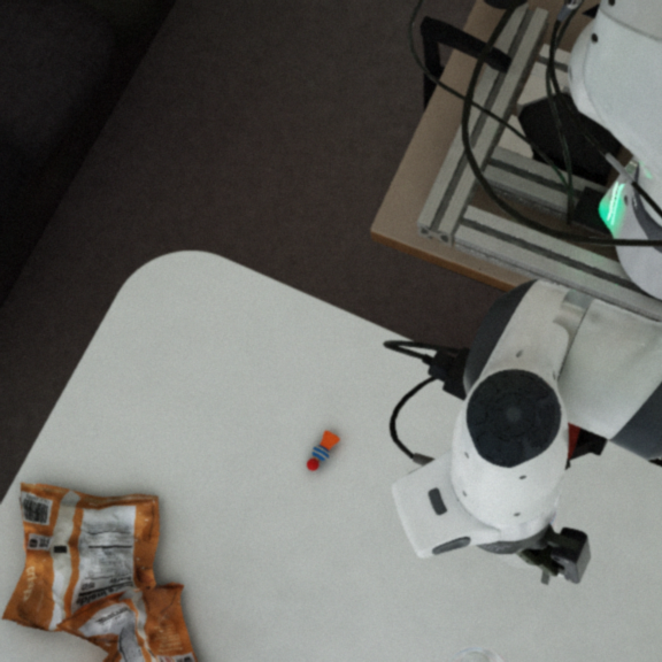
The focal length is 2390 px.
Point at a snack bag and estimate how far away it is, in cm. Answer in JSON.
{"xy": [117, 543], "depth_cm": 228.3}
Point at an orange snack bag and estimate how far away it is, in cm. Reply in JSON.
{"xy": [160, 608], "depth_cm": 225.9}
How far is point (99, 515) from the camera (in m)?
2.30
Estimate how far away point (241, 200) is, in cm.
324.3
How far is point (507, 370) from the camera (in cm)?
174.0
